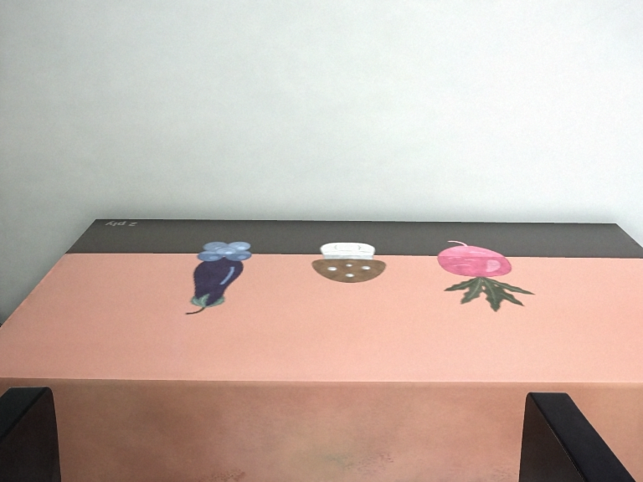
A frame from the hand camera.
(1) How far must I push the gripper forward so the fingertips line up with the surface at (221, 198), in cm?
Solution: 16.6 cm
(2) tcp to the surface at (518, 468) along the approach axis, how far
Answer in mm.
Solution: 50 mm
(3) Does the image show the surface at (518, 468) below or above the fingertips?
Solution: below
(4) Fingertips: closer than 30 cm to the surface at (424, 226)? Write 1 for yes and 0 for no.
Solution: 1
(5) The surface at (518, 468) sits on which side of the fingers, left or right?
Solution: right
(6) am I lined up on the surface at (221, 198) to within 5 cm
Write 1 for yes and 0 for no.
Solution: 1
